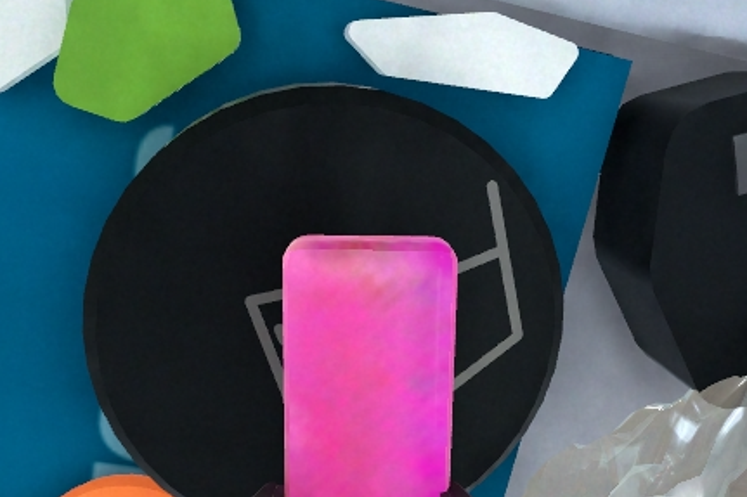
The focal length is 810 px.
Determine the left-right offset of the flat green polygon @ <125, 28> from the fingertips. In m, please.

left 0.042m

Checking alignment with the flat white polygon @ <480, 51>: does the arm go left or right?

right

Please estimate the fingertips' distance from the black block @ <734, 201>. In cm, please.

9.7cm

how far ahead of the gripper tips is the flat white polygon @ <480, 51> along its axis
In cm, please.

7.8cm

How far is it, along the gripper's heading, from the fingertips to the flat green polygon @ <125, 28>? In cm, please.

7.1cm

